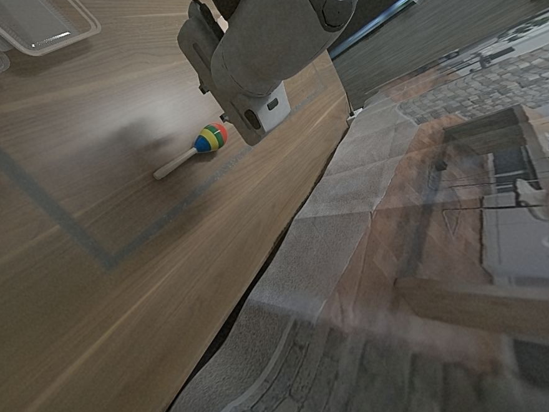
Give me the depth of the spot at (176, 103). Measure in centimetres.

44.8 centimeters

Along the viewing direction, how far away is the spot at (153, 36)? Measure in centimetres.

42.8 centimeters

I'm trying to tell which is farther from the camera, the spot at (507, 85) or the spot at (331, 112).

the spot at (331, 112)

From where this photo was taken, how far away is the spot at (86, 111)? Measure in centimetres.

33.0 centimeters

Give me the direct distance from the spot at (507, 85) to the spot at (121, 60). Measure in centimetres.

89.5 centimeters

